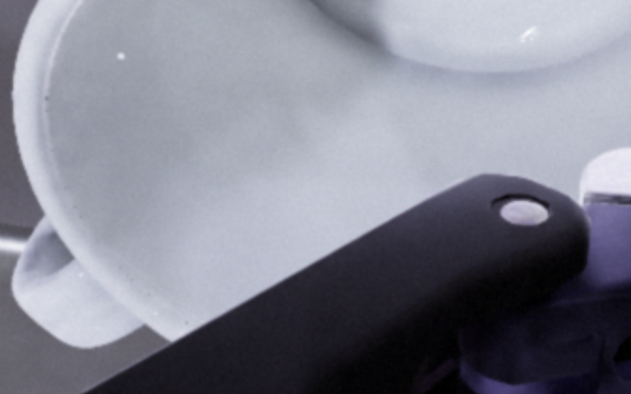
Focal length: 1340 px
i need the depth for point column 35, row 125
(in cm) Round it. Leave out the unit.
16
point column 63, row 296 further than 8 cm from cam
yes
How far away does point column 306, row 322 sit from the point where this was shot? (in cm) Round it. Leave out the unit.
10
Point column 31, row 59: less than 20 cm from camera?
yes
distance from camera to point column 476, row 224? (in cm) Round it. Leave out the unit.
11
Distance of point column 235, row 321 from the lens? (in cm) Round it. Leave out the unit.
10
